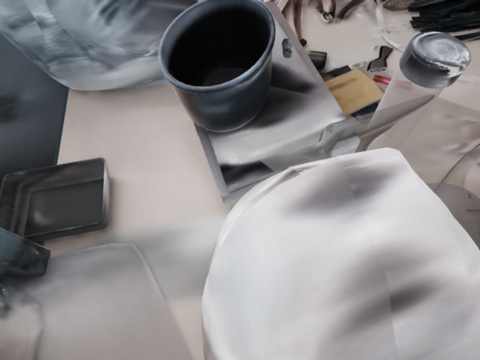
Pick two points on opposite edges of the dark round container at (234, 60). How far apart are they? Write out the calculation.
True size ≈ 13.4 cm
Opposite edges: (159, 65), (271, 65)
Apparent size = 271 - 159 = 112 px
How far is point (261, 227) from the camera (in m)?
0.191
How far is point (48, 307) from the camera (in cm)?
44.7
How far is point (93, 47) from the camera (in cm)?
52.9
